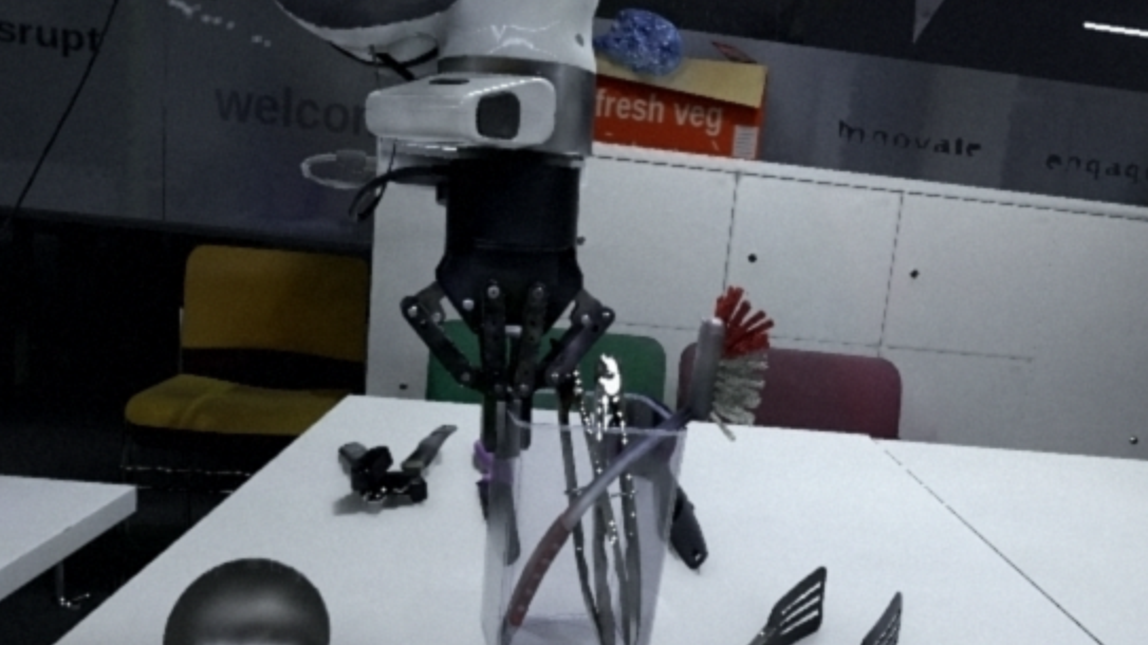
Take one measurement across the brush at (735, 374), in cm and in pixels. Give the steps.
True size: about 4.5 cm
Opposite edges: (695, 357), (763, 387)
Apparent size = sqrt((763 - 695)^2 + (387 - 357)^2) = 74 px
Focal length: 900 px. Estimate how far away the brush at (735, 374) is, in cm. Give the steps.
Distance from the camera = focal length * true size / apparent size = 900 * 4.5 / 74 = 54.7 cm
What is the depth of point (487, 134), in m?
0.44
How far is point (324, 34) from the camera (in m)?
0.47
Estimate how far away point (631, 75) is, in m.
2.13
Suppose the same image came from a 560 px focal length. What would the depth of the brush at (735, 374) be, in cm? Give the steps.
Distance from the camera = focal length * true size / apparent size = 560 * 4.5 / 74 = 34.1 cm
